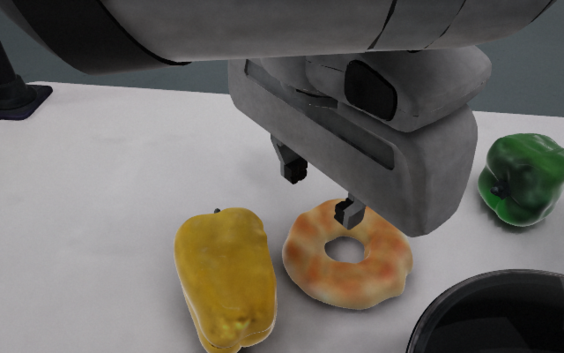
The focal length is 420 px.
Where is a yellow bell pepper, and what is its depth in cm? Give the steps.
Pixel: (242, 298)
Edge pixels: (210, 213), (248, 346)
Apparent size = √((248 - 210)² + (346 - 213)²) = 138 px
Physical size ≈ 9.5 cm
Distance from the camera = focal length × physical size / apparent size = 420 × 9.5 / 138 = 28.9 cm
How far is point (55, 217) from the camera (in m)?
0.391
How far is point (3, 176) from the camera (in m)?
0.431
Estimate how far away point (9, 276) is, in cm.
34.3
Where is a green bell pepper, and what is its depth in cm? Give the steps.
Pixel: (535, 165)
Edge pixels: (520, 133), (520, 225)
Apparent size = 225 - 133 = 92 px
Physical size ≈ 8.5 cm
Distance from the camera = focal length × physical size / apparent size = 420 × 8.5 / 92 = 38.8 cm
